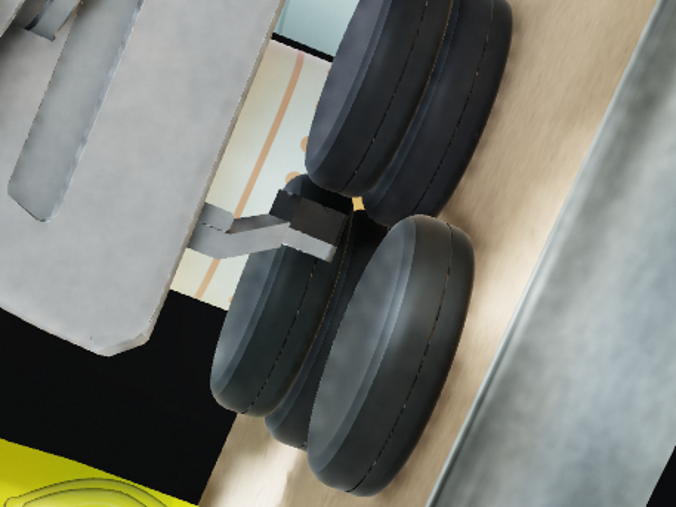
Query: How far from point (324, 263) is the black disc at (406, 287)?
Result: Approximately 95 mm.
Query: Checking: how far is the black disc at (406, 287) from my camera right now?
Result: Approximately 599 mm.
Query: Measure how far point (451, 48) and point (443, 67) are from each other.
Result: Approximately 7 mm.
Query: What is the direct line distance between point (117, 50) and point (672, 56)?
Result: Approximately 162 mm.
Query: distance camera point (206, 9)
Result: Approximately 621 mm.
